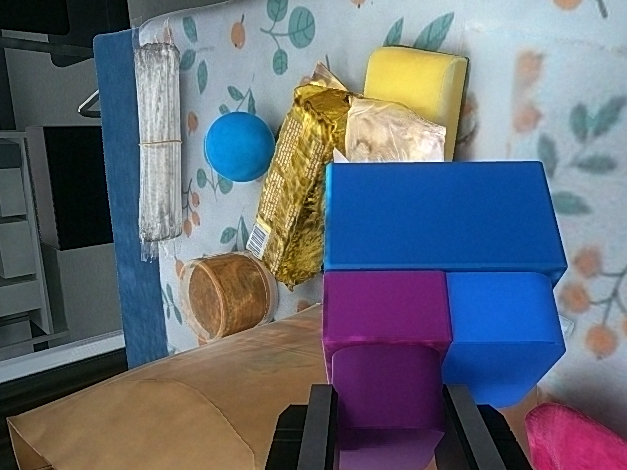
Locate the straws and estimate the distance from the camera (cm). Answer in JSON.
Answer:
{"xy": [166, 230], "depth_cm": 62.4}

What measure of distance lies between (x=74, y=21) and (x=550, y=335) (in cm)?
150.7

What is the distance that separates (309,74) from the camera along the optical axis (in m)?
0.457

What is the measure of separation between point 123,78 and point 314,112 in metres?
0.414

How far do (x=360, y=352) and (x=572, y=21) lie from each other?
0.862 feet

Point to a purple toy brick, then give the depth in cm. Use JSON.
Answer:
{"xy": [377, 328], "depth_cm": 12.6}

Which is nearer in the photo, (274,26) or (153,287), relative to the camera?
(274,26)

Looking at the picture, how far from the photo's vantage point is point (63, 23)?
1.117 meters

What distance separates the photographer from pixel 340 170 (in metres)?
0.153

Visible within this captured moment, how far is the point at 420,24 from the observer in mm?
368

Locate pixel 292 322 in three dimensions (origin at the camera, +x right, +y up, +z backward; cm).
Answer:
(-1.7, -7.2, -43.9)

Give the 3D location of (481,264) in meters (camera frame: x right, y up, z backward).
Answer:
(0.043, -0.008, -0.133)

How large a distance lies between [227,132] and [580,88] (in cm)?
28.1

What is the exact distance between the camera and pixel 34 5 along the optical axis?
3.547ft

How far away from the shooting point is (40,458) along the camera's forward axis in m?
0.333

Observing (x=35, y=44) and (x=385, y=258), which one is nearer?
(x=385, y=258)

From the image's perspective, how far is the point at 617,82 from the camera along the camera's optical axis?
28.1cm

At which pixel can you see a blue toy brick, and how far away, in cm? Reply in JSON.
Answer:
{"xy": [366, 221], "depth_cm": 14.3}

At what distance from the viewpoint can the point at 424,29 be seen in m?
0.367

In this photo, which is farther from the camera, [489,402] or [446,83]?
[446,83]

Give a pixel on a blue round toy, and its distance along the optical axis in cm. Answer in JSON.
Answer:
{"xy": [251, 151], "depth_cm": 46.8}
